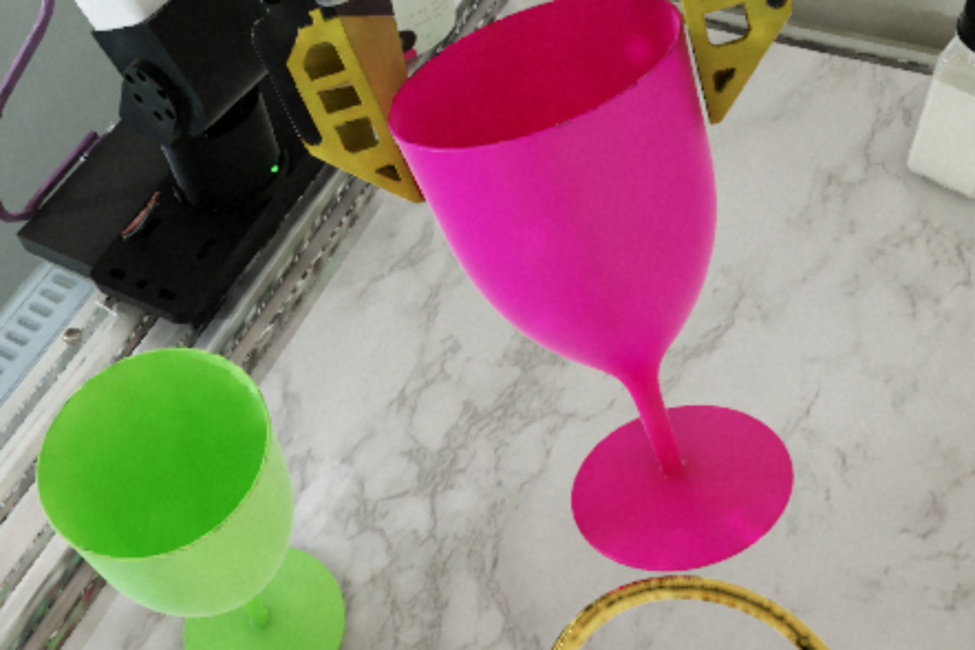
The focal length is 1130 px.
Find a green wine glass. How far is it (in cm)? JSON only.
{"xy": [201, 470], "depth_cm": 46.6}
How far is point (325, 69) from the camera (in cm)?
32.7
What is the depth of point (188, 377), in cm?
42.7
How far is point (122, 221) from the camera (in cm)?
66.6
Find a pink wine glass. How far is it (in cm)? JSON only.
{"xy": [585, 199], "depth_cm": 28.5}
